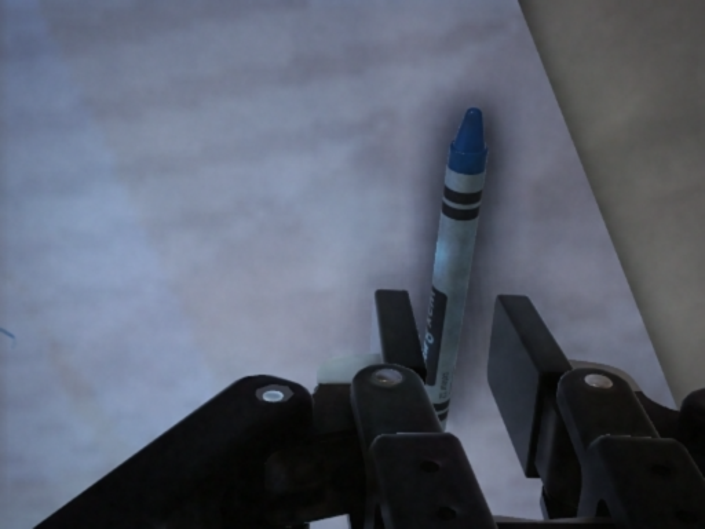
[request] For a student exercise: find the displacement, in the gripper frame, from the fingertips to point (329, 131). Answer in a sentence.
[reply] The move that takes the tool tip to point (329, 131), in its own frame, is 1.0 in to the left, 1.7 in up and 0.3 in forward.
[request] Is point (181, 143) less than 7 in away from the gripper tips or not? Yes or no?
[reply] Yes.
[request] distance left right from fingers to point (324, 192)? Answer in a sentence.
[reply] The left-right offset of point (324, 192) with respect to the end effector is 1.1 in to the left.
[request] In this picture, how far from the camera is point (324, 192)? Answer in a sentence.
[reply] The z-distance from the camera to point (324, 192) is 6.8 in.
